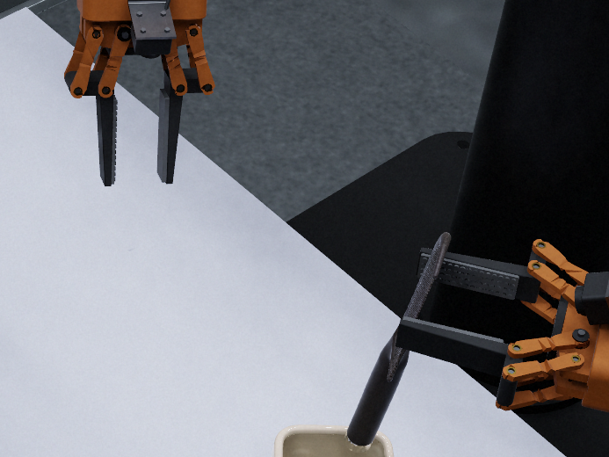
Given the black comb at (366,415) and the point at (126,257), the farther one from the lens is the point at (126,257).
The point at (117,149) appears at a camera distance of 190 centimeters.
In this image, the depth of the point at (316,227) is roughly 219 centimeters.
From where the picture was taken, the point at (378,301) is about 181 centimeters away.
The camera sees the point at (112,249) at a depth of 182 centimeters.
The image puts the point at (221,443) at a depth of 170 centimeters.
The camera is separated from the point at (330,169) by 283 centimeters.
